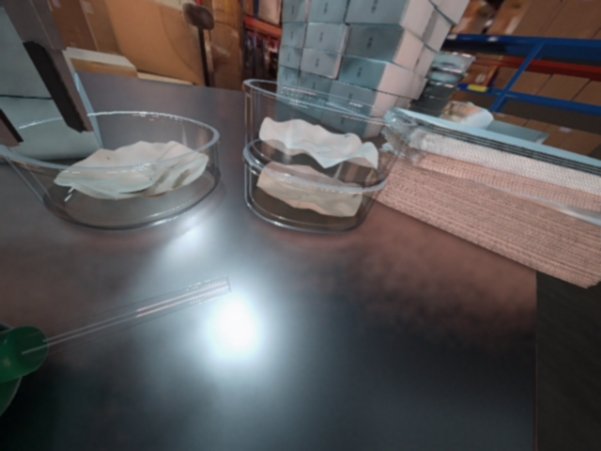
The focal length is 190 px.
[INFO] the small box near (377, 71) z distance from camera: 20.8 inches
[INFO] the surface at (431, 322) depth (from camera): 6.1 inches
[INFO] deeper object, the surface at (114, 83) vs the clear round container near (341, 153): the surface at (114, 83)
